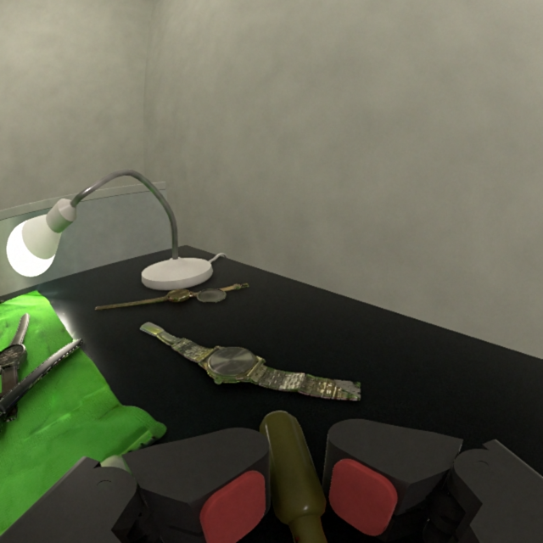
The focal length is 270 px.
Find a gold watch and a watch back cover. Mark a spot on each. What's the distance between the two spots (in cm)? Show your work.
Gold watch: pixel (176, 295), depth ≈ 33.4 cm
Watch back cover: pixel (210, 295), depth ≈ 34.4 cm
Gap in the image plane ≈ 4.5 cm
Depth gap = 34.4 − 33.4 = 1.0 cm
Straight-line distance = √(gap in the image plane² + depth gap²) = √(4.5² + 1.0²) = 4.6 cm
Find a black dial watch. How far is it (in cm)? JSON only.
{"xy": [13, 400], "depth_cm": 12.1}
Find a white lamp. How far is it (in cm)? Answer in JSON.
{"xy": [42, 232], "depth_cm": 27.3}
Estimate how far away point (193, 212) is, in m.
1.439
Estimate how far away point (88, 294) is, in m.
0.347
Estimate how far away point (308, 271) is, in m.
0.968
